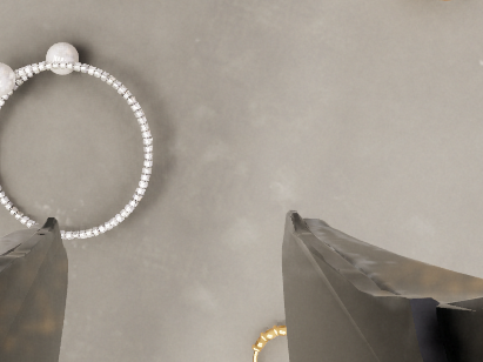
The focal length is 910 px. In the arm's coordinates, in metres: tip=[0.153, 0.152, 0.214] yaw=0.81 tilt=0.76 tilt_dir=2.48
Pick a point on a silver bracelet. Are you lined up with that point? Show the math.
Silver bracelet: pixel (7, 81)
Spot straight below the gripper: (228, 168)
Error right in the picture ≈ -0.068 m
Error up in the picture ≈ 0.026 m
Picture right, in the arm's axes = (cos(yaw), sin(yaw)) = (cos(0.81), sin(0.81)) = (0.689, 0.724)
Picture up, in the arm's axes = (-sin(yaw), cos(yaw)) = (-0.724, 0.689)
Move = error right × picture right + error up × picture up = -0.068 × (0.689, 0.724) + 0.026 × (-0.724, 0.689) = (-0.066, -0.031) m
Target = tip + move = (0.153, 0.152) + (-0.066, -0.031) = (0.087, 0.121) m
Length of the move = √((-0.066)² + (-0.031)²) = 0.073 m
Lined up (within 0.02 m)? 0.073 ≥ 0.02, so no
